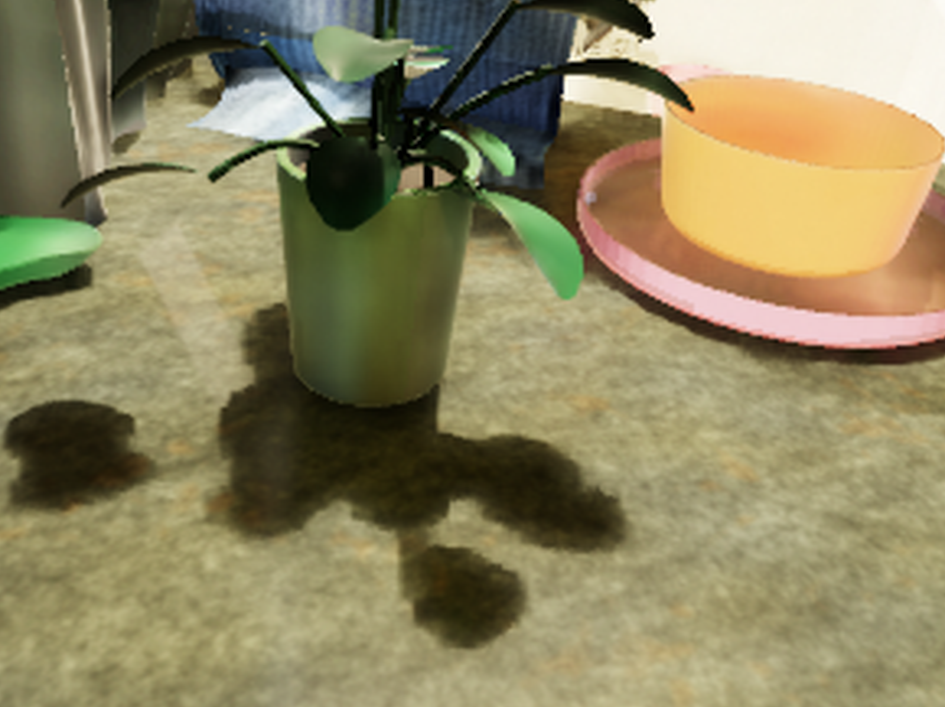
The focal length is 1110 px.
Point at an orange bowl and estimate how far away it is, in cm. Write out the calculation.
Position in the image: (842, 190)
Edge pixels: (661, 156), (924, 199)
Apparent span = √((924 − 661)² + (199 − 156)²) = 266 px
Real span ≈ 10.7 cm
Depth = focal length × real span / apparent span = 1110 × 10.7 / 266 = 44.7 cm
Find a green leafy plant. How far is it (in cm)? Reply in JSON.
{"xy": [340, 229], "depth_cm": 31.0}
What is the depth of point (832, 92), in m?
0.524
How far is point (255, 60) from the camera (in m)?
0.596
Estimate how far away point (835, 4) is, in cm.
127.0
